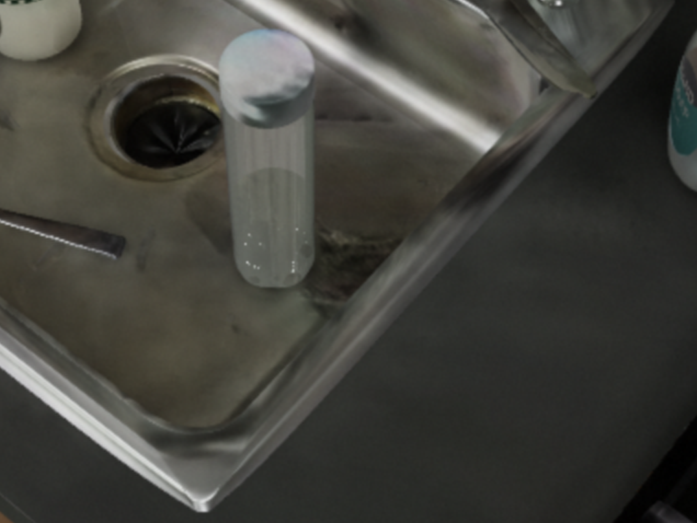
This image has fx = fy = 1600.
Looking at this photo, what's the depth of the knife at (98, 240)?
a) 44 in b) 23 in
a

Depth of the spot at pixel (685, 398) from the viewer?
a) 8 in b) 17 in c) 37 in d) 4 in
c

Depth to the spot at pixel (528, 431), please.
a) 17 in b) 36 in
b

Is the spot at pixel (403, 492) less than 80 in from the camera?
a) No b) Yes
b

